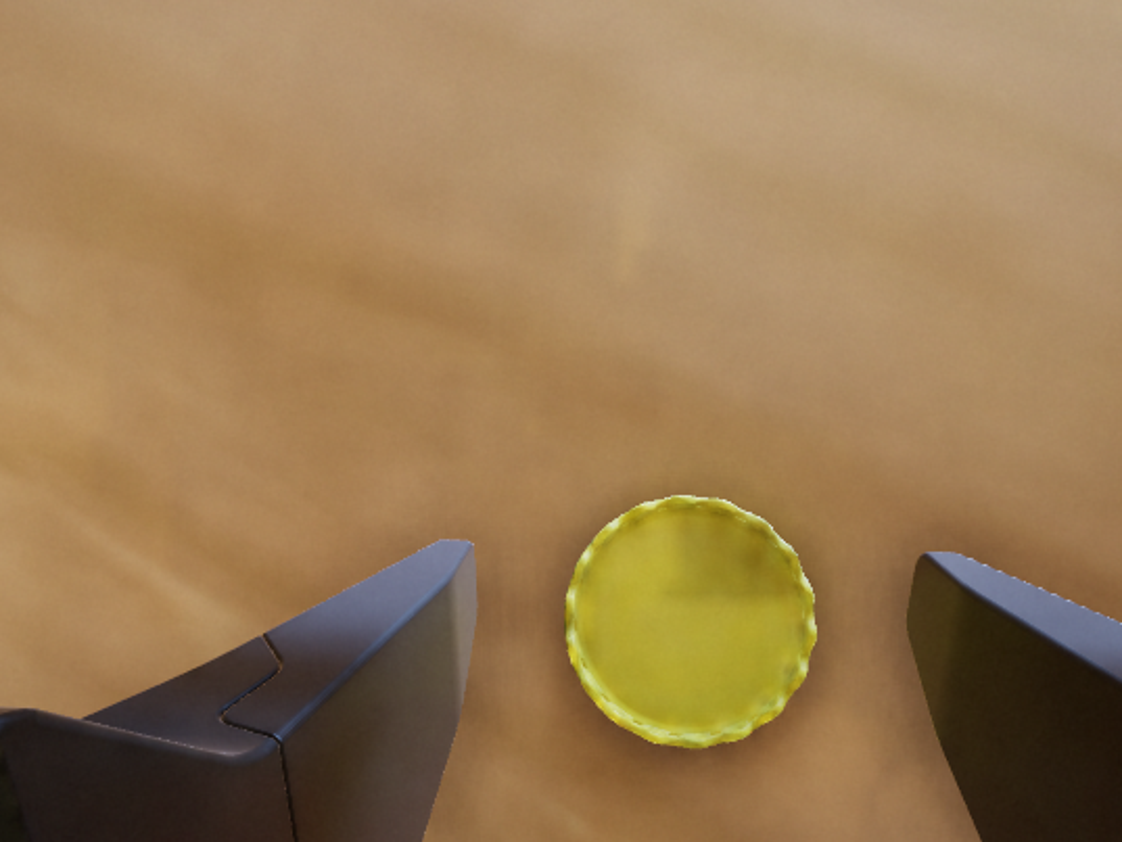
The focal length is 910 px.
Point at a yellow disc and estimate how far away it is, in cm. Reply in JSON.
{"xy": [707, 671], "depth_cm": 11.6}
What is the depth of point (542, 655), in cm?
12.2
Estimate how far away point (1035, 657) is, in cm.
7.9
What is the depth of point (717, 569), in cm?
11.8
